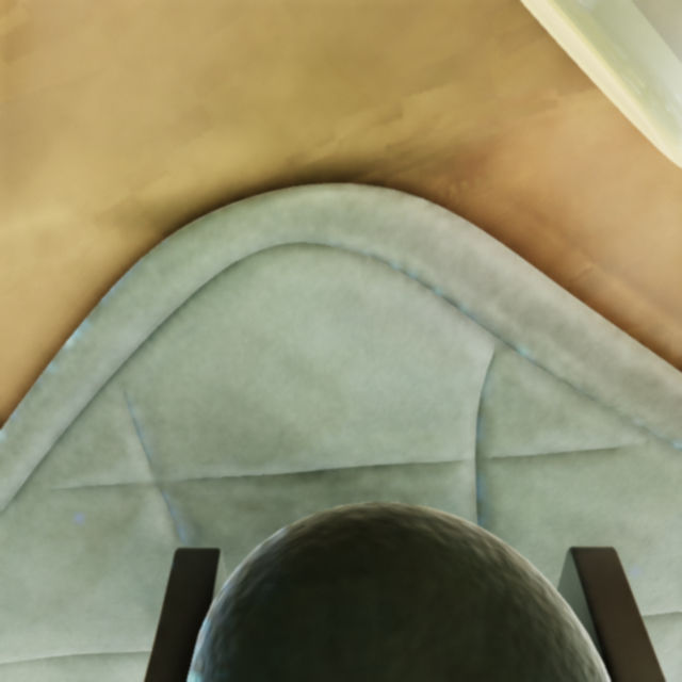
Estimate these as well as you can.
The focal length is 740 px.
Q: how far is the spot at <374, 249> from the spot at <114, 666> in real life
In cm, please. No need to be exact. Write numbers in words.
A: Eleven centimetres.
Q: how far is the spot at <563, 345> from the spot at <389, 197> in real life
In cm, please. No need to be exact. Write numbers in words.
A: Four centimetres.
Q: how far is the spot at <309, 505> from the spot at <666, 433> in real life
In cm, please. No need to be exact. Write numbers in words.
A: Six centimetres.
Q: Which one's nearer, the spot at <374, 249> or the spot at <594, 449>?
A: The spot at <374, 249>.
